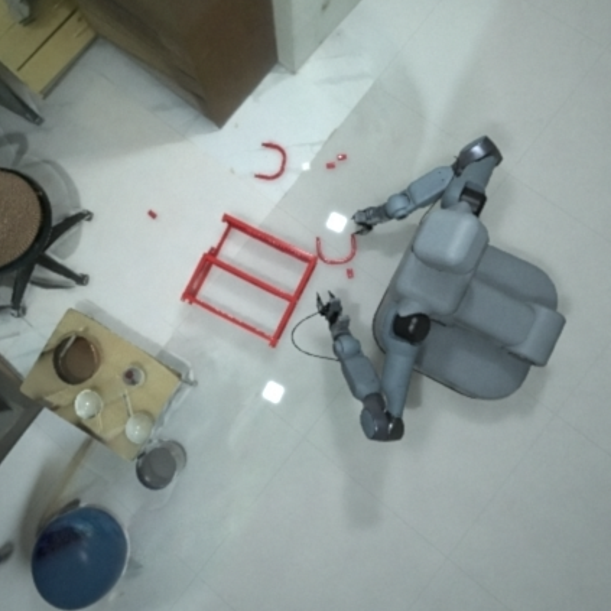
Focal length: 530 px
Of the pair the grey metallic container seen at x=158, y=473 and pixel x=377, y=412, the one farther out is the grey metallic container seen at x=158, y=473.
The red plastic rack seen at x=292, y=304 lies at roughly 224cm from the camera.
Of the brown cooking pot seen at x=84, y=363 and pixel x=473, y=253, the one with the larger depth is the brown cooking pot seen at x=84, y=363.
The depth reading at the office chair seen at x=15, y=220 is 192cm.
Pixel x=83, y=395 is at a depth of 209cm.
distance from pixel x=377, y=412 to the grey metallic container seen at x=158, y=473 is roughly 114cm
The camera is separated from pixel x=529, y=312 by 197cm.
